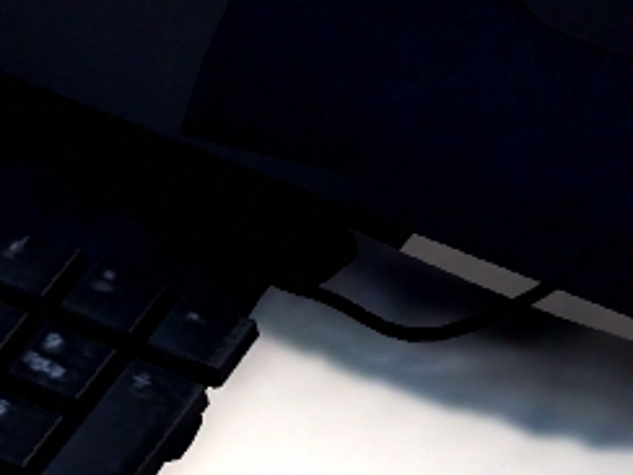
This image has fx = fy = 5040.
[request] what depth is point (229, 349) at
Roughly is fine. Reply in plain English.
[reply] I'd estimate 37 inches.
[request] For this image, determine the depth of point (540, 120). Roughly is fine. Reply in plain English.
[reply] 35 inches from the camera.
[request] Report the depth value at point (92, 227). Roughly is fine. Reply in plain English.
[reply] 38 inches.
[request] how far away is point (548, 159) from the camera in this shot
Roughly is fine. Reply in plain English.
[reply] Estimated at 35 inches.
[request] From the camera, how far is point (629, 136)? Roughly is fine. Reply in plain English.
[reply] It's about 35 inches away.
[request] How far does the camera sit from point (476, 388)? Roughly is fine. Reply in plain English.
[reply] Point (476, 388) sits about 37 inches away.
